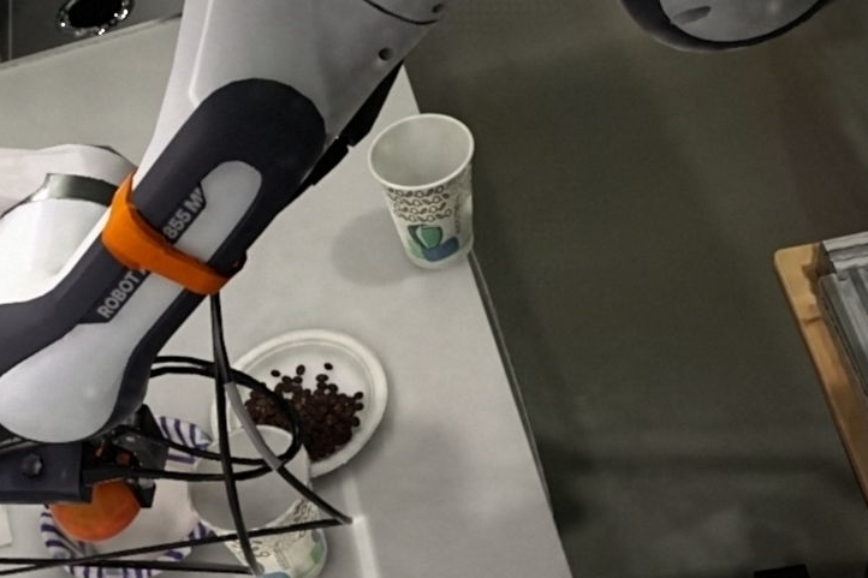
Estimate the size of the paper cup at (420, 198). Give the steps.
Actual size: about 13.3 cm
Edge pixels: (420, 114), (420, 265)
Size in pixels = 265 - 114 = 151 px
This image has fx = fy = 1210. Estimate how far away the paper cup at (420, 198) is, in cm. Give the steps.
Distance from the camera = focal length * actual size / size in pixels = 1210 * 13.3 / 151 = 106.6 cm
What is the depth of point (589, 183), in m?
2.289
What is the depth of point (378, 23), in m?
0.527
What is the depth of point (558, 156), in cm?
234.8
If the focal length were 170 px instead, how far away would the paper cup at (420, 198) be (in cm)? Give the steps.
Distance from the camera = focal length * actual size / size in pixels = 170 * 13.3 / 151 = 15.0 cm
